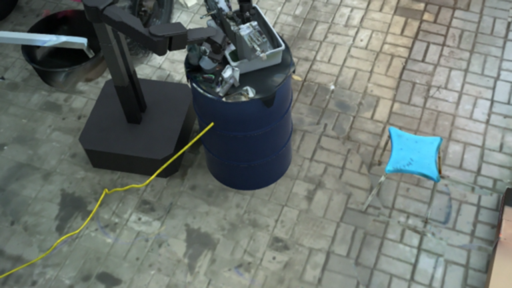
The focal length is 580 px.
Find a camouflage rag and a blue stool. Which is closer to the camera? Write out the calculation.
Camouflage rag: pixel (244, 97), depth: about 288.2 cm
Blue stool: pixel (418, 151), depth: about 319.6 cm
Depths: 288.2 < 319.6
Closer to the camera: camouflage rag
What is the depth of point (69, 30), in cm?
439.9
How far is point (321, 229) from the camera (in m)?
3.39
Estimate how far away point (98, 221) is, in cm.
348.9
